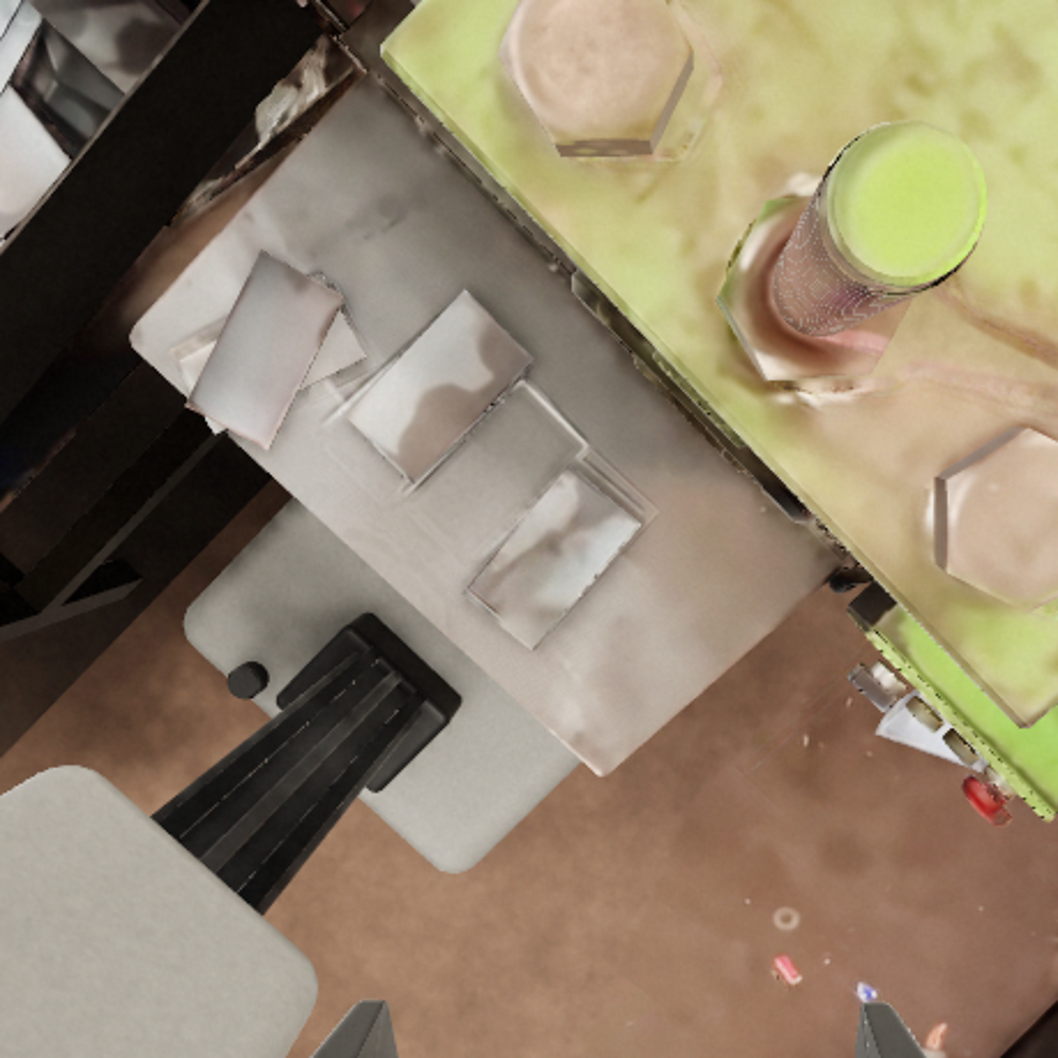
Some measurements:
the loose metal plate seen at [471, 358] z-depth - 67.5 centimeters
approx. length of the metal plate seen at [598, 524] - 11.4 centimeters
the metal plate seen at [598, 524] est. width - 6.0 centimeters
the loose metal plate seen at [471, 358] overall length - 11.5 centimeters
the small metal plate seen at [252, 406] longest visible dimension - 11.4 centimeters
